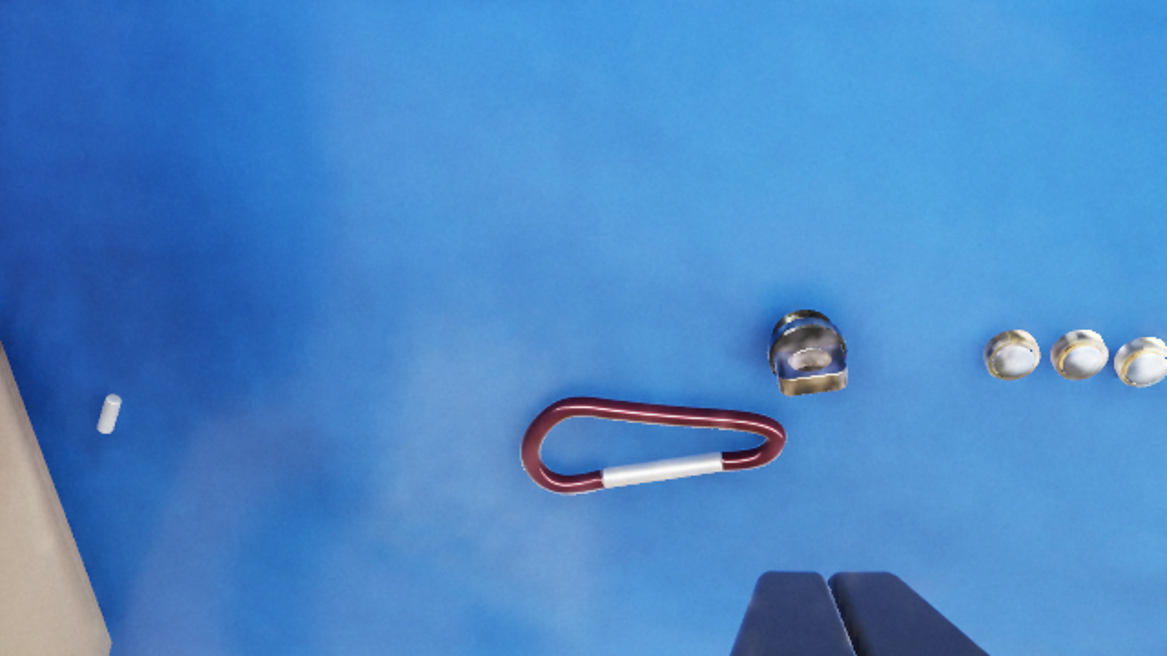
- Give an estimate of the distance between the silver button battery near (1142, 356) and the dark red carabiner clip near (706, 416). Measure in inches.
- 2.8 in
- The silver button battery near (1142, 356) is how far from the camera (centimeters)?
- 22.7 cm
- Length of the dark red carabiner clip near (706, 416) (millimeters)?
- 45 mm
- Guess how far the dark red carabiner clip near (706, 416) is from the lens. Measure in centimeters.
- 23.5 cm
